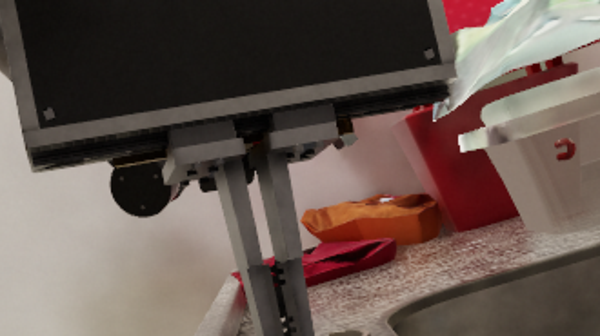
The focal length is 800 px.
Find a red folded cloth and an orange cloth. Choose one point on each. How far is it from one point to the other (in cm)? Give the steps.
Red folded cloth: at (330, 258), depth ≈ 72.6 cm
Orange cloth: at (420, 213), depth ≈ 77.5 cm
Difference in the image plane ≈ 10.6 cm
Depth difference = 77.5 − 72.6 = 4.9 cm
Total distance = √(difference in the image plane² + depth difference²) = √(10.6² + 4.9²) = 11.7 cm
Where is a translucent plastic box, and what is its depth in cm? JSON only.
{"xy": [591, 168], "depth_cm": 55.3}
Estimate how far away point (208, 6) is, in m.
0.284
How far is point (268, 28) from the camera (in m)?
0.286
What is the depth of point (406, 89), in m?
0.298
